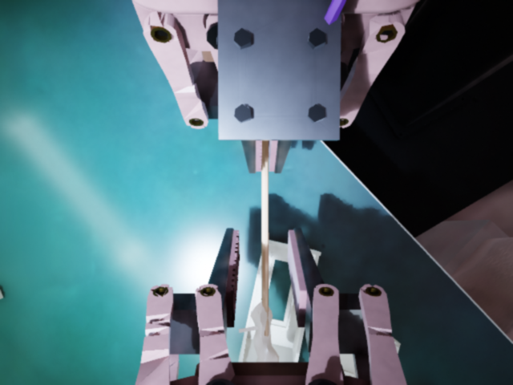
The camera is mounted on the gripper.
required lateral move for the surface at (301, 336)	Right
range to the surface at (508, 29) from gripper tips	0.432 meters
end effector lateral offset to the surface at (272, 322)	0.009 meters right
axial distance tip to the surface at (272, 322)	0.069 meters
the surface at (301, 336) depth along approach from the fingertips	0.047 meters
